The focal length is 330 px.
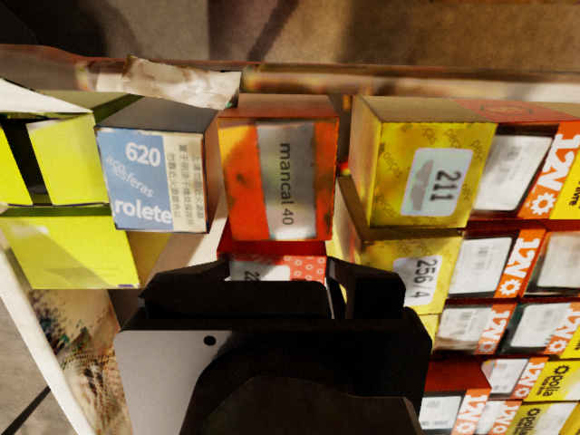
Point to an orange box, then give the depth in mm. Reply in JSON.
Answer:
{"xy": [262, 197], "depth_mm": 159}

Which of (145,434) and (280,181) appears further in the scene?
(280,181)

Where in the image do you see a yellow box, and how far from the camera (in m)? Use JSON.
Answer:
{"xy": [408, 172], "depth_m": 0.164}

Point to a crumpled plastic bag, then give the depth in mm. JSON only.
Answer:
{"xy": [224, 82], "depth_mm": 147}

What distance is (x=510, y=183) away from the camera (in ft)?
0.606

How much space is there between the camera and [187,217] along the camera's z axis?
183mm

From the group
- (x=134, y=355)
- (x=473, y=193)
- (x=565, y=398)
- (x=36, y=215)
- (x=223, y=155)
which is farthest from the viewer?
(x=565, y=398)

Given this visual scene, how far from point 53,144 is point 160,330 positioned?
4.88 inches

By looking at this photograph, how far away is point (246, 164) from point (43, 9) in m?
0.706

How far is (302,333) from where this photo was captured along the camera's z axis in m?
0.105

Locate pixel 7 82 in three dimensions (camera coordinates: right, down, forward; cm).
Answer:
(-9.8, -4.7, 11.7)

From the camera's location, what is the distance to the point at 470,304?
8.84 inches

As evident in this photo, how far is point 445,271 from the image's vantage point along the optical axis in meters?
0.191

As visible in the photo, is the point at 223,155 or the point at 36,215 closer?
the point at 223,155

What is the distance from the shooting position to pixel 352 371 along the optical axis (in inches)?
4.35

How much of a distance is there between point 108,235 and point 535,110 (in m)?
0.258

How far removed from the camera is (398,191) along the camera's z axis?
16.9cm

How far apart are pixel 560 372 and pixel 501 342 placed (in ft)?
0.232

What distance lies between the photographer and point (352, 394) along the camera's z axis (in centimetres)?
10.6

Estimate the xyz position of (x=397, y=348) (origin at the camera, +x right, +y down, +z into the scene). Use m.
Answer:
(0.034, 0.042, 0.107)
